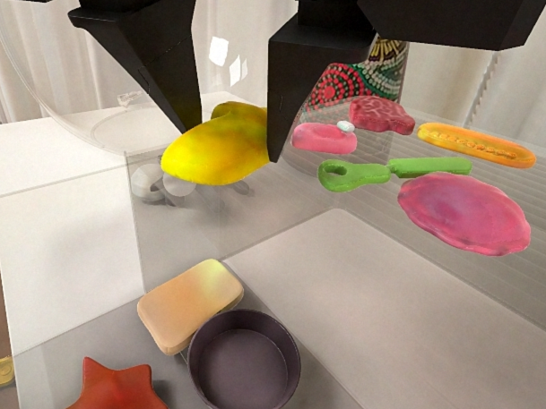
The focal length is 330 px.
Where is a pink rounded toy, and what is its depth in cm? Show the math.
Location: (333, 142)
Opposite edges: (323, 124), (323, 152)
Size in pixels = 152 − 124 = 28 px
True size ≈ 1.8 cm
Depth = focal length × true size ÷ size in pixels = 330 × 1.8 ÷ 28 = 21.2 cm
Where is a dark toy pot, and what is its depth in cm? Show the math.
Location: (249, 374)
Opposite edges: (198, 394), (289, 333)
Size in pixels = √((289 − 198)² + (394 − 333)²) = 110 px
True size ≈ 6.6 cm
Depth = focal length × true size ÷ size in pixels = 330 × 6.6 ÷ 110 = 19.8 cm
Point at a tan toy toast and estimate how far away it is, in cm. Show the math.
Location: (223, 291)
Opposite edges: (149, 331), (233, 275)
Size in pixels = √((233 − 149)² + (331 − 275)²) = 101 px
True size ≈ 7.3 cm
Depth = focal length × true size ÷ size in pixels = 330 × 7.3 ÷ 101 = 23.9 cm
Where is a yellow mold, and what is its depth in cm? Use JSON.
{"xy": [235, 127], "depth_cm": 15.9}
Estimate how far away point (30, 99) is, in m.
1.377
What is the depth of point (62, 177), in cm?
41.2
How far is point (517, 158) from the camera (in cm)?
20.2
